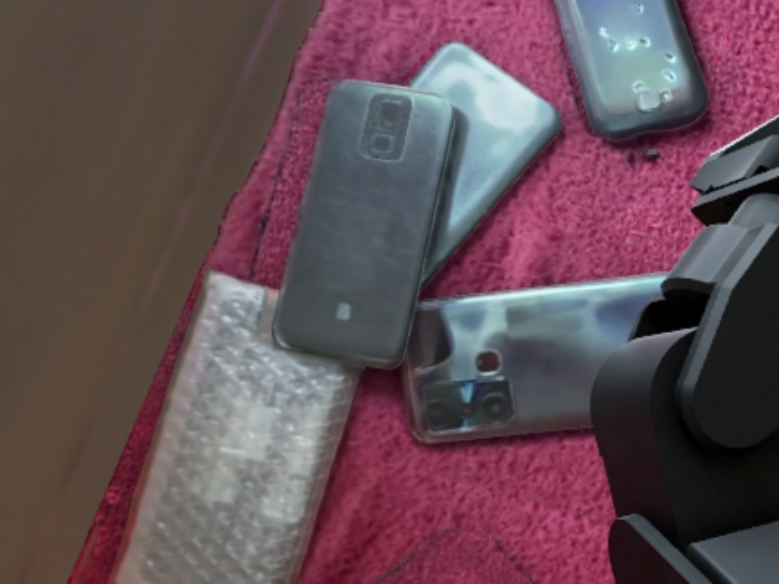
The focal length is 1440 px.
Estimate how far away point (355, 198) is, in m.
0.755
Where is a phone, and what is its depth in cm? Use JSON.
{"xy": [333, 250], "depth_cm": 75.0}
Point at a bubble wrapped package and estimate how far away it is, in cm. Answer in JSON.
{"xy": [238, 566], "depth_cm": 72.4}
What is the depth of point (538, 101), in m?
0.765
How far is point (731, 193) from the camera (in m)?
0.566
